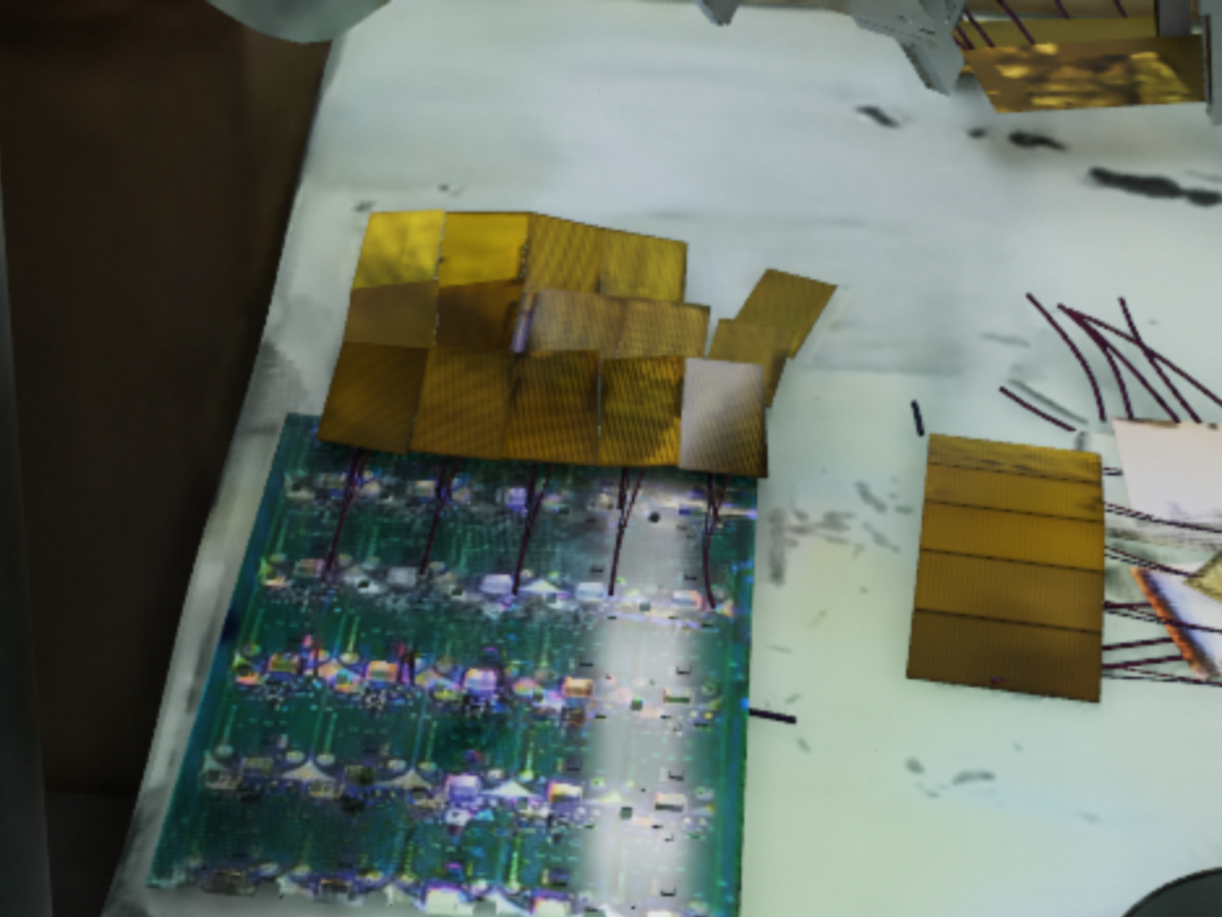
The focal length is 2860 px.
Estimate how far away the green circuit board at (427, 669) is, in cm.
75.9
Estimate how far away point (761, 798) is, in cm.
72.4
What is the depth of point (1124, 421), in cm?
86.7
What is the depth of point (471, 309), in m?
0.905
